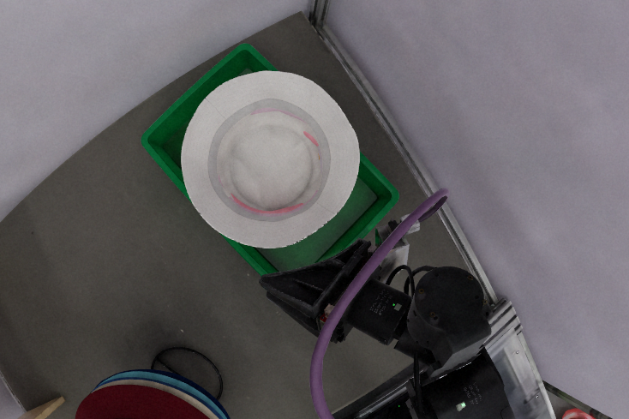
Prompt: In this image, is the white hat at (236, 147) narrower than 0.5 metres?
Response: Yes.

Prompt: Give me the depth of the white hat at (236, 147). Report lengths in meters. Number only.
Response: 0.531

